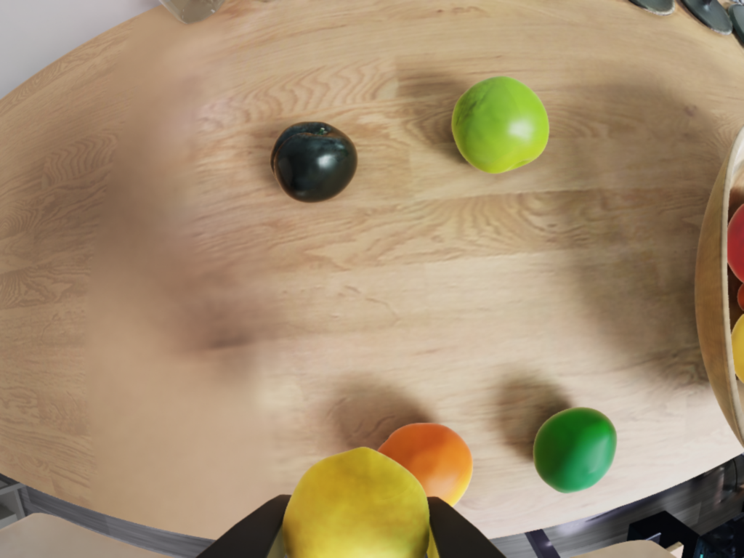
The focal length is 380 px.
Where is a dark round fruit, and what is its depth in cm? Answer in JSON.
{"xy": [314, 171], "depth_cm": 25.4}
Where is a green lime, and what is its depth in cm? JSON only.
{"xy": [566, 462], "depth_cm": 21.2}
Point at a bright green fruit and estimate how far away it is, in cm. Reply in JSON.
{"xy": [484, 130], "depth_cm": 24.0}
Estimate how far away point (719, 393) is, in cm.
17.6
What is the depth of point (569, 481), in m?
0.210
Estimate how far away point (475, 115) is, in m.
0.241
